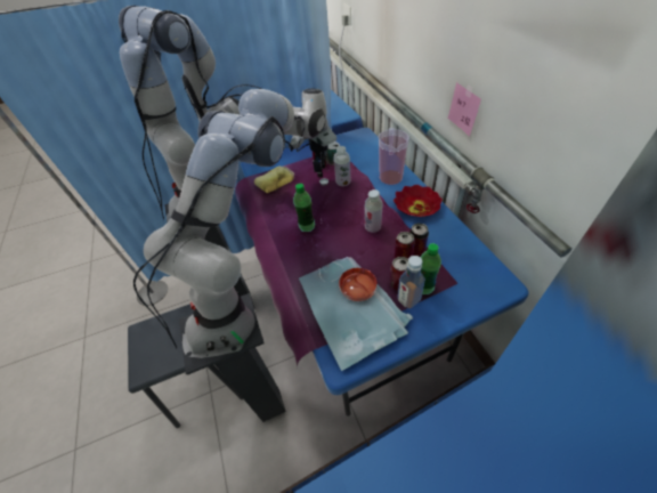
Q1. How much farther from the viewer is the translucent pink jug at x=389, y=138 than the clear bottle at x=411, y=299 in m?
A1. 0.42 metres

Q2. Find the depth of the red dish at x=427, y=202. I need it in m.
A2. 1.40 metres

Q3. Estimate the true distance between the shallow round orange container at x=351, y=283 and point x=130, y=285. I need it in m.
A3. 1.70 metres

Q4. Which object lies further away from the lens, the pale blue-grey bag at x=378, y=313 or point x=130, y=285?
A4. Point x=130, y=285

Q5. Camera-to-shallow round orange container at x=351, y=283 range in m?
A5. 1.13 metres

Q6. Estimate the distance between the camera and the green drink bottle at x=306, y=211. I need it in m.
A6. 1.27 metres

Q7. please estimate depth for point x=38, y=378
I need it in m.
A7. 1.87 metres

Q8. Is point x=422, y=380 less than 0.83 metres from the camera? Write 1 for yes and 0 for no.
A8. 0

